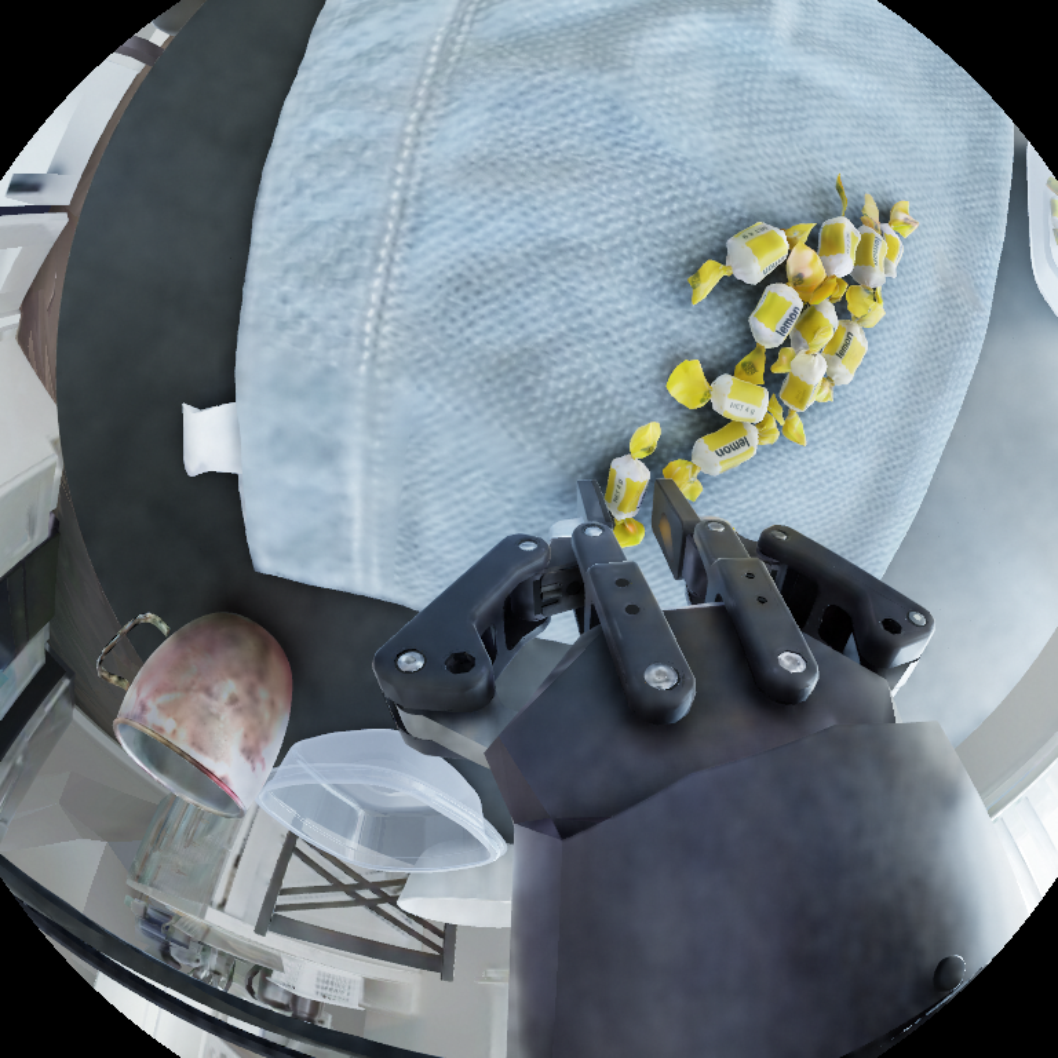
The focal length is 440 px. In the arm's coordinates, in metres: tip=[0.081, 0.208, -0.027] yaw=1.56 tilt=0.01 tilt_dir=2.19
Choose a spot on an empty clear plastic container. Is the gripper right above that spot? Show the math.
Empty clear plastic container: pixel (396, 795)
Going straight down, the gripper lands at: (620, 493)
Offset right in the picture ≈ -0.159 m
Offset up in the picture ≈ -0.269 m
Picture right, in the arm's axes = (cos(yaw), sin(yaw)) = (cos(1.56), sin(1.56)) = (0.011, 1.000)
Picture up, in the arm's axes = (-sin(yaw), cos(yaw)) = (-1.000, 0.011)
Move = offset right × picture right + offset up × picture up = -0.159 × (0.011, 1.000) + (-0.269) × (-1.000, 0.011) = (0.267, -0.162) m
Goal = tip + move = (0.081, 0.208) + (0.267, -0.162) = (0.348, 0.046) m
Distance to move = √(0.267² + (-0.162)²) = 0.312 m
Lined up (within 0.02 m)? 0.312 ≥ 0.02, so no
